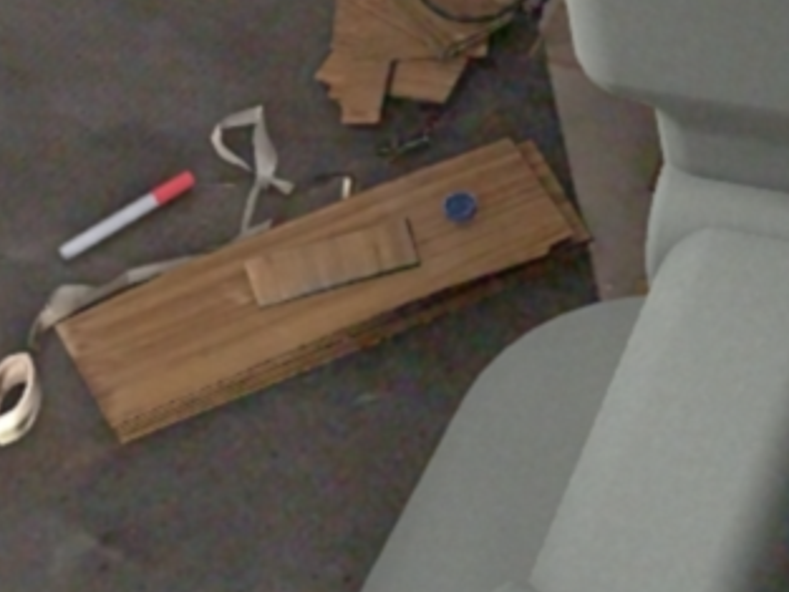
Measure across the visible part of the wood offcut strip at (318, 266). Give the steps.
True size ≈ 15.5 cm
Endpoints: (252, 285), (415, 241)
Size in pixels = √((415 − 252)² + (285 − 241)²) = 169 px
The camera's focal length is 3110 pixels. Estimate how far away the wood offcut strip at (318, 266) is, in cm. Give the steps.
Depth = focal length × true size ÷ size in pixels = 3110 × 15.5 ÷ 169 = 285.2 cm
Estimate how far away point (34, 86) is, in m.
3.17
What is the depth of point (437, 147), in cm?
301.5
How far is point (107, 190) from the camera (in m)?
3.04
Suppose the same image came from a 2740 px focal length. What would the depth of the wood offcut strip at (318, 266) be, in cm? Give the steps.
Depth = focal length × true size ÷ size in pixels = 2740 × 15.5 ÷ 169 = 251.3 cm
